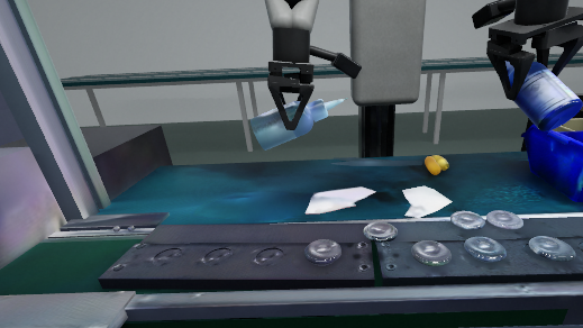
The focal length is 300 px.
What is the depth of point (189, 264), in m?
0.303
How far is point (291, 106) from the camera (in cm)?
48.2
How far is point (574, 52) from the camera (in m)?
0.395
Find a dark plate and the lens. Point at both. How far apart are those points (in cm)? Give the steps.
Dark plate: pixel (230, 255), depth ~ 31.6 cm
Lens: pixel (424, 253), depth ~ 29.2 cm
Gap in the image plane ~ 19.8 cm
Depth gap = 31.6 - 29.2 = 2.4 cm
Distance = sqrt(gap in the image plane**2 + depth gap**2) = sqrt(19.8**2 + 2.4**2) = 19.9 cm
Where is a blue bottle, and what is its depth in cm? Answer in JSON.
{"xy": [266, 131], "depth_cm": 47.9}
